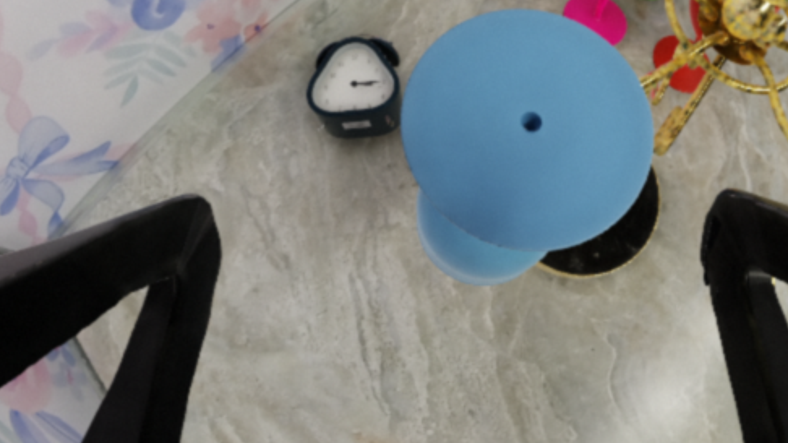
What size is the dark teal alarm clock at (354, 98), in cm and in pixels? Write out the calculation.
Actual span ≈ 9.7 cm
Edges: (349, 35), (358, 137)
Span in the image = sqrt((358 - 349)^2 + (137 - 35)^2) = 102 px
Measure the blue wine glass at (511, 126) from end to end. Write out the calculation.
Actual span ≈ 7.3 cm
Edges: (459, 24), (573, 246)
Span in the image = sqrt((573 - 459)^2 + (246 - 24)^2) = 250 px
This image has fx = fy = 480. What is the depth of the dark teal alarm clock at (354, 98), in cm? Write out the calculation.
Depth = focal length * actual span / span in the image = 480 * 9.7 / 102 = 45.6 cm
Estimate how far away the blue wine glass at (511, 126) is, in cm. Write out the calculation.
Depth = focal length * actual span / span in the image = 480 * 7.3 / 250 = 14.0 cm
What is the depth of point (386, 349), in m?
0.400
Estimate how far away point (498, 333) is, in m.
0.402
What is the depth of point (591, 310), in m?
0.406
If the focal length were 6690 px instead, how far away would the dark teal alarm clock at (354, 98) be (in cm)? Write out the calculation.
Depth = focal length * actual span / span in the image = 6690 * 9.7 / 102 = 636.2 cm
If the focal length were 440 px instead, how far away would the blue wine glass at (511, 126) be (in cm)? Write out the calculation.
Depth = focal length * actual span / span in the image = 440 * 7.3 / 250 = 12.8 cm
